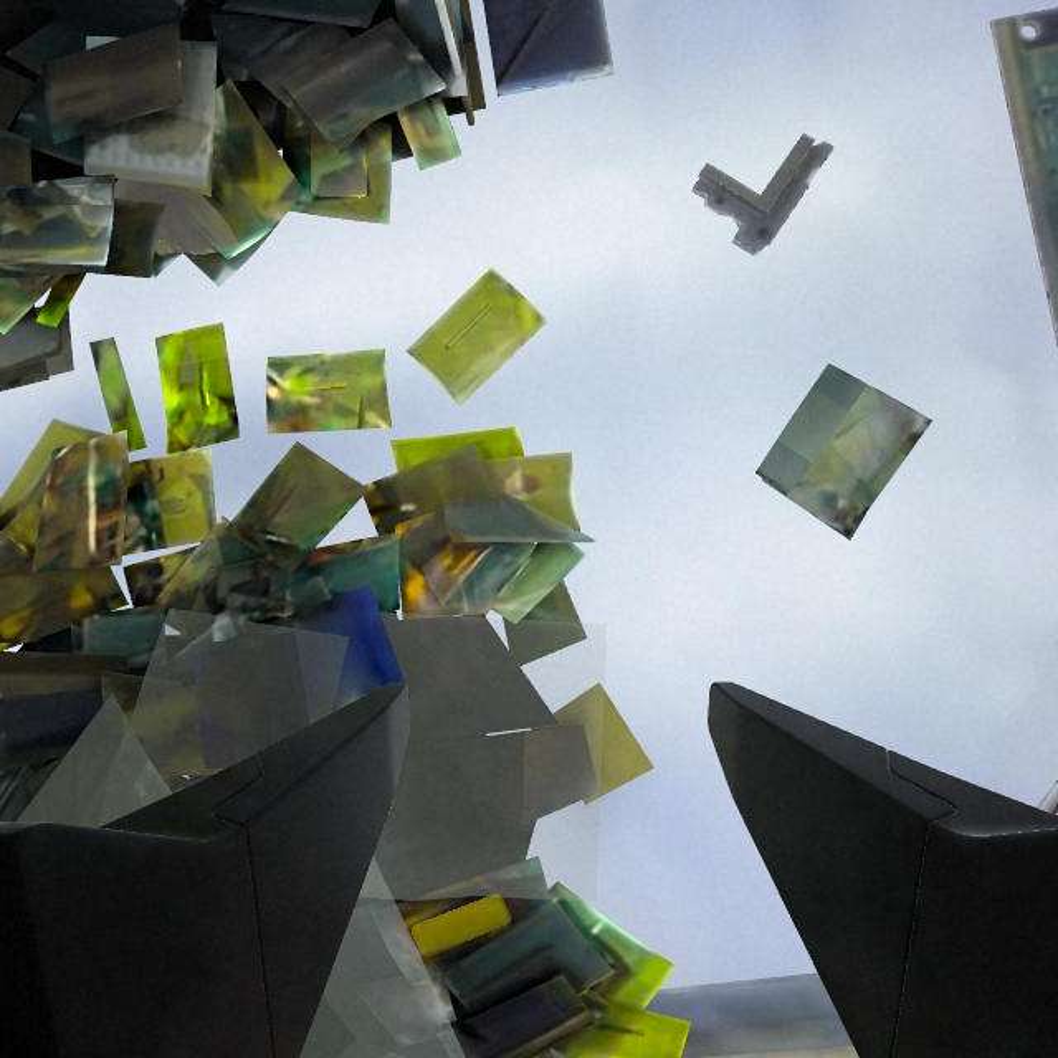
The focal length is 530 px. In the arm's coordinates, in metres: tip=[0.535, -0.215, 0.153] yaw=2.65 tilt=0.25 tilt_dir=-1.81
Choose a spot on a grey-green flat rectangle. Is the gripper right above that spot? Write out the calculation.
Grey-green flat rectangle: at (830, 462)
Where the gripper would land: (560, 658)
Error right in the picture ≈ 0.086 m
Error up in the picture ≈ 0.061 m
Picture right, in the arm's axes = (cos(yaw), sin(yaw)) = (cos(2.65), sin(2.65)) = (-0.882, 0.472)
Picture up, in the arm's axes = (-sin(yaw), cos(yaw)) = (-0.472, -0.882)
Move = error right × picture right + error up × picture up = 0.086 × (-0.882, 0.472) + 0.061 × (-0.472, -0.882) = (-0.105, -0.013) m
New position = tip + move = (0.535, -0.215) + (-0.105, -0.013) = (0.430, -0.228) m
Distance to move = √((-0.105)² + (-0.013)²) = 0.106 m
Lined up (within 0.02 m)? 0.106 ≥ 0.02, so no
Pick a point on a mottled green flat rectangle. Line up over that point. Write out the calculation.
Mottled green flat rectangle: at (343, 381)
Where the gripper would land: (560, 658)
Error right in the picture ≈ -0.074 m
Error up in the picture ≈ 0.092 m
Picture right, in the arm's axes = (cos(yaw), sin(yaw)) = (cos(2.65), sin(2.65)) = (-0.882, 0.472)
Picture up, in the arm's axes = (-sin(yaw), cos(yaw)) = (-0.472, -0.882)
Move = error right × picture right + error up × picture up = -0.074 × (-0.882, 0.472) + 0.092 × (-0.472, -0.882) = (0.022, -0.116) m
New position = tip + move = (0.535, -0.215) + (0.022, -0.116) = (0.557, -0.331) m
Distance to move = √(0.022² + (-0.116)²) = 0.118 m
Already lined up (within 0.02 m)? 0.118 ≥ 0.02, so no
